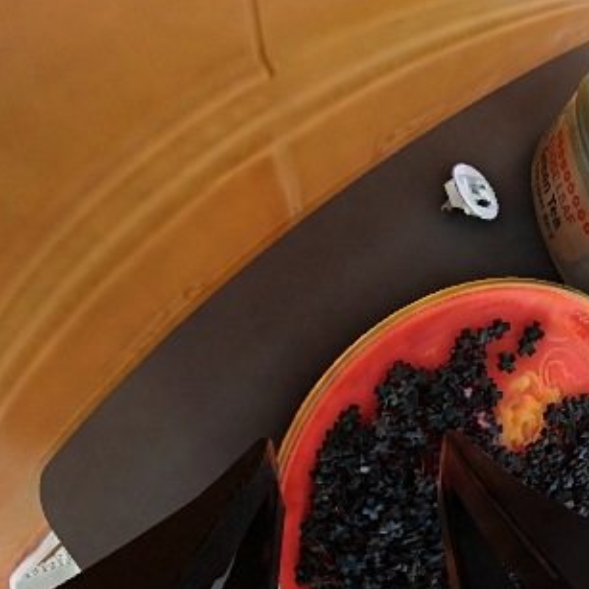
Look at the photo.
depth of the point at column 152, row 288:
154 mm
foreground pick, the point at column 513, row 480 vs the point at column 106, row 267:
the point at column 513, row 480
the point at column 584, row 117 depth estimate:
119 mm
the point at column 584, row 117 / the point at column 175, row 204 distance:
184 mm
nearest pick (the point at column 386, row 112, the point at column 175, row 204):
the point at column 175, row 204
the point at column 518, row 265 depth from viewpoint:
168 mm
